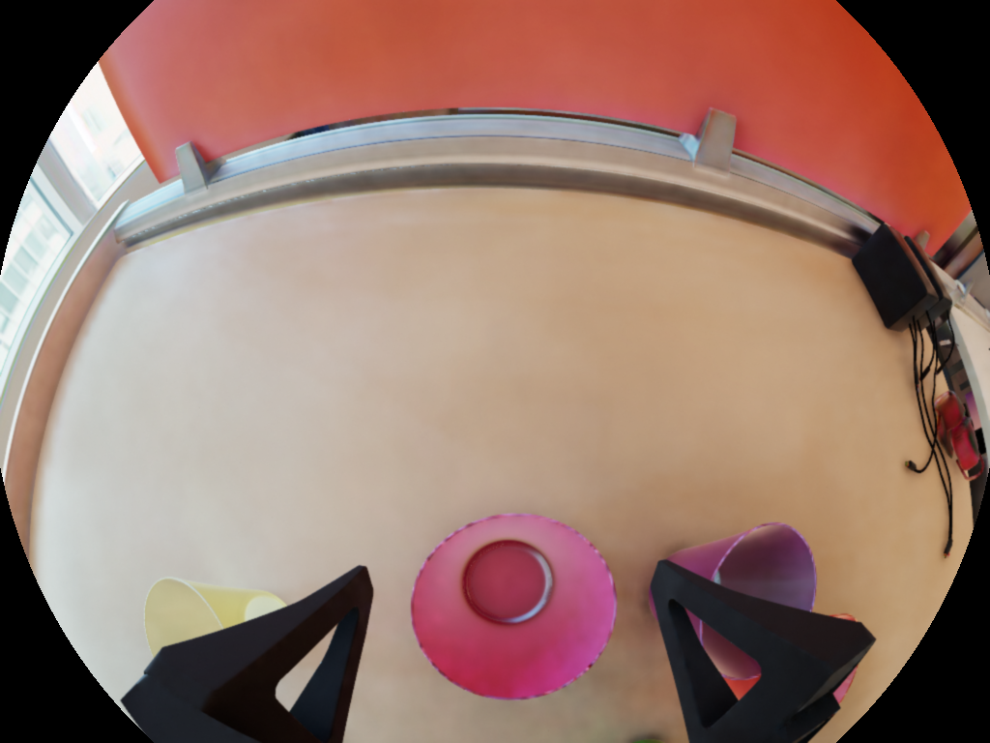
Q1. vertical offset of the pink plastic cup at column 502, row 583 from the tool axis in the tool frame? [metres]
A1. down: 0.070 m

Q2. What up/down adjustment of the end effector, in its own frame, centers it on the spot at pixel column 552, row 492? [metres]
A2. down: 0.027 m

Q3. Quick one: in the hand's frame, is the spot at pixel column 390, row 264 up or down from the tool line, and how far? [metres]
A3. up: 0.124 m

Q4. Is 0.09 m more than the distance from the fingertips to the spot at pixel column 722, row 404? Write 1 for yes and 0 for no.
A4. 0

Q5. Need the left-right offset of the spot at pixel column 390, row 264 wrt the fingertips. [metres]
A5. left: 0.101 m

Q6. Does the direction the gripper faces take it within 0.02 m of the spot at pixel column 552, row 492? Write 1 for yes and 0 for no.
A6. 0

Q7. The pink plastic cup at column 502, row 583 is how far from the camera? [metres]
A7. about 0.180 m

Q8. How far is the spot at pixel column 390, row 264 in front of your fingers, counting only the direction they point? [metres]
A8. about 0.222 m

